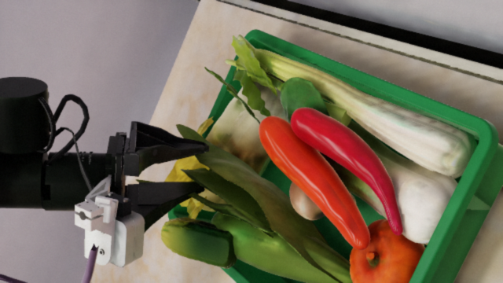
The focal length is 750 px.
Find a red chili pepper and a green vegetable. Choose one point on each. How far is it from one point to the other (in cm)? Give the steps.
Red chili pepper: at (320, 134), depth ~ 67.7 cm
Green vegetable: at (258, 208), depth ~ 77.1 cm
Difference in the image plane ~ 9.3 cm
Depth difference = 77.1 - 67.7 = 9.4 cm
Total distance = sqrt(difference in the image plane**2 + depth difference**2) = sqrt(9.3**2 + 9.4**2) = 13.2 cm
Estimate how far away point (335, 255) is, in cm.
72.0
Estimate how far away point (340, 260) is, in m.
0.717
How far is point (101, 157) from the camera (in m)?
0.706
